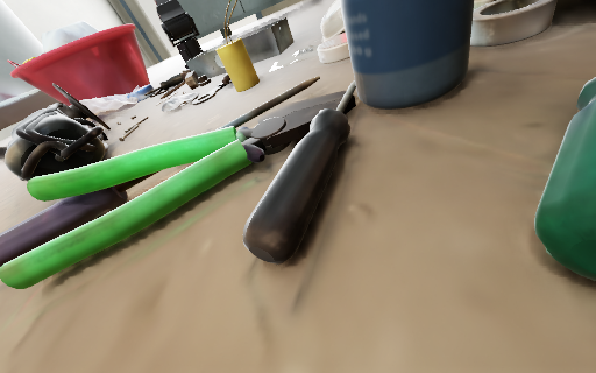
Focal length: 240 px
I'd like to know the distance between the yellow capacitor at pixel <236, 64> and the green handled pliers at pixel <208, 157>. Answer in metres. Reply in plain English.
About 0.210 m, straight-line.
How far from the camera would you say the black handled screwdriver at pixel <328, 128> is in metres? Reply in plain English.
0.123 m or so.
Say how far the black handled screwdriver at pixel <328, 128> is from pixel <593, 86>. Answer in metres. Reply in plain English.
About 0.095 m apart.
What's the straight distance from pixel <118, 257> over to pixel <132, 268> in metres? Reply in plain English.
0.020 m
